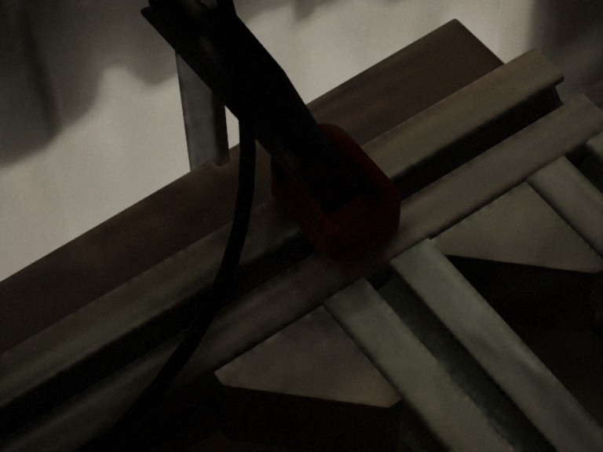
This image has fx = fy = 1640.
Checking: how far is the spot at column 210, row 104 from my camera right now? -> Looks like 50.9 centimeters.
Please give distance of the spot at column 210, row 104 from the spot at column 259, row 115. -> Somewhere around 4.3 centimeters.
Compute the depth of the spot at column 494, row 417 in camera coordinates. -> The depth is 45.3 centimeters.
